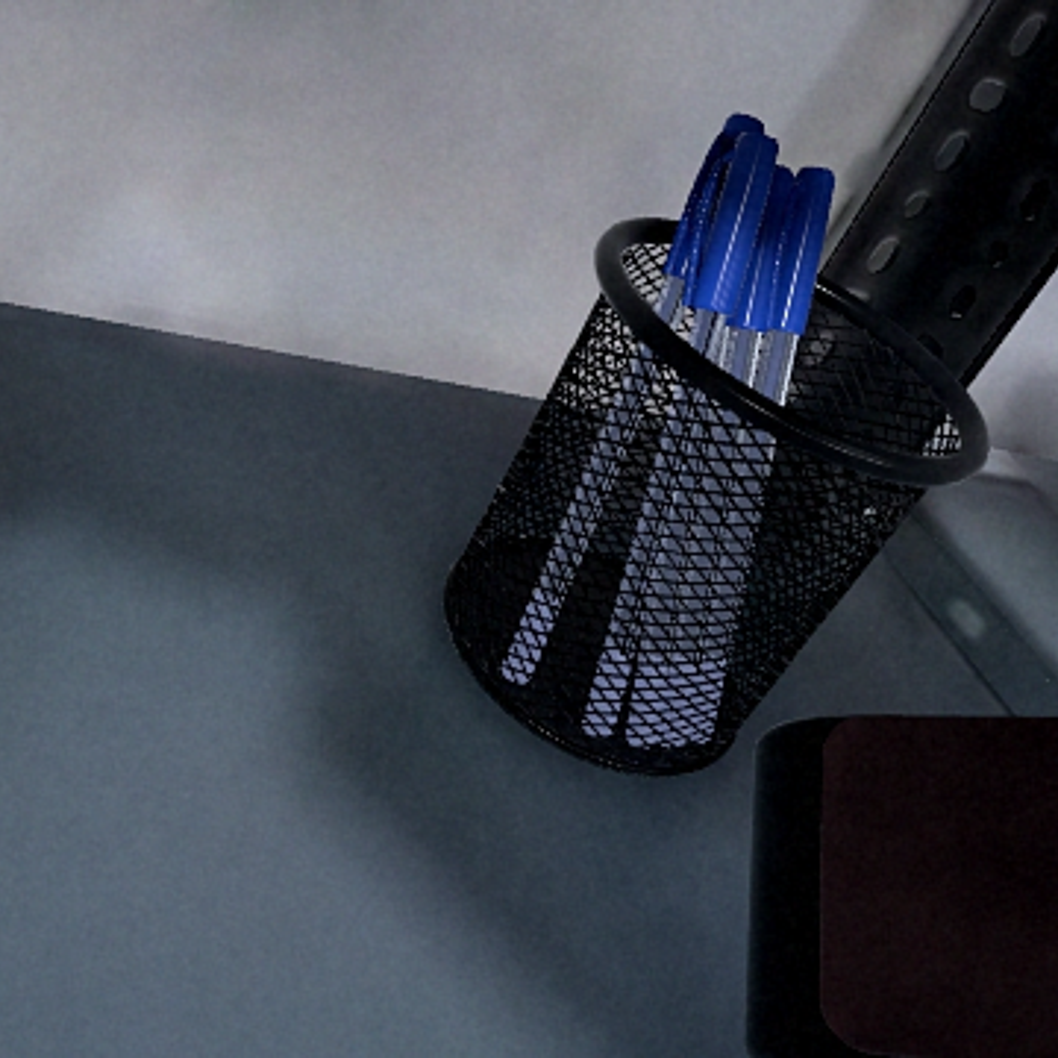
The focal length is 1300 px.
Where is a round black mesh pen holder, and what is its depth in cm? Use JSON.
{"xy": [477, 645], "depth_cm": 31.4}
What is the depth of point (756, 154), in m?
0.278
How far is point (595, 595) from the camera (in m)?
0.351
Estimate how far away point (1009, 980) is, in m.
0.079
